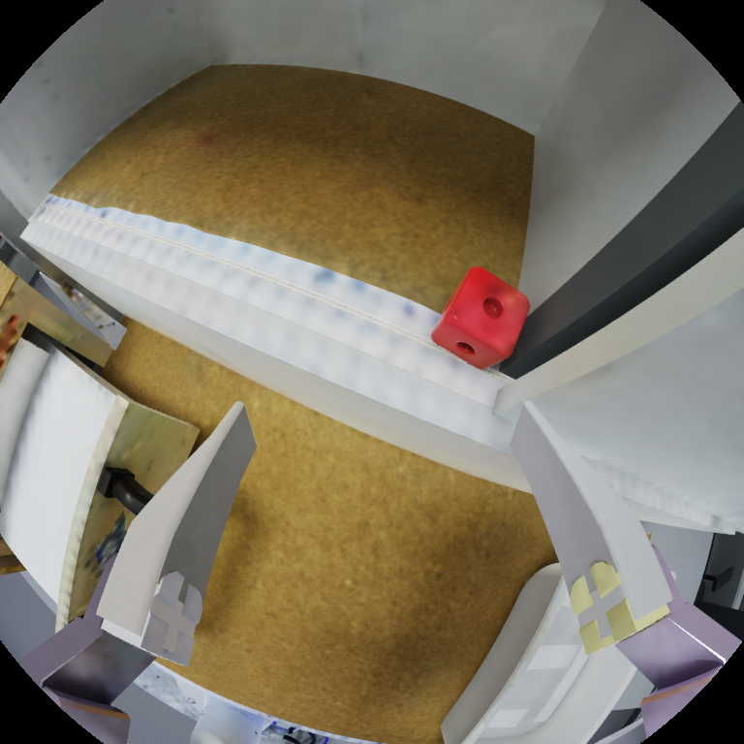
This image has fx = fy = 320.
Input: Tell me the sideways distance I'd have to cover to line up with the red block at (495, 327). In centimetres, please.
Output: The left-right offset of the red block at (495, 327) with respect to the end effector is 5.2 centimetres right.
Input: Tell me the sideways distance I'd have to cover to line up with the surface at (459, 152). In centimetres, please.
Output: The left-right offset of the surface at (459, 152) with respect to the end effector is 7.5 centimetres right.
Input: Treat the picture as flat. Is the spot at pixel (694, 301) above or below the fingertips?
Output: In the picture, the spot at pixel (694, 301) is above the fingertips.
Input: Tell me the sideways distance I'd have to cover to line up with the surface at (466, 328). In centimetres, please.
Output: The left-right offset of the surface at (466, 328) with respect to the end effector is 3.8 centimetres right.
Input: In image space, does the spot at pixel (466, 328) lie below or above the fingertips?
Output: The spot at pixel (466, 328) appears above the fingertips in the 2D image.
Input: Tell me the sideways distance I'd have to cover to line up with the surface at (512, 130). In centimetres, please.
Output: The left-right offset of the surface at (512, 130) with respect to the end effector is 15.8 centimetres right.
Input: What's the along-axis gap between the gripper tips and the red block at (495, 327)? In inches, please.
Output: The axial distance from the jaws to the red block at (495, 327) is 2.2 inches.
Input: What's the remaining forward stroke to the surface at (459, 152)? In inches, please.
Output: Ignoring sideways offset, the surface at (459, 152) is ahead of the fingertips along the gripper's pointing direction by 8.9 inches.
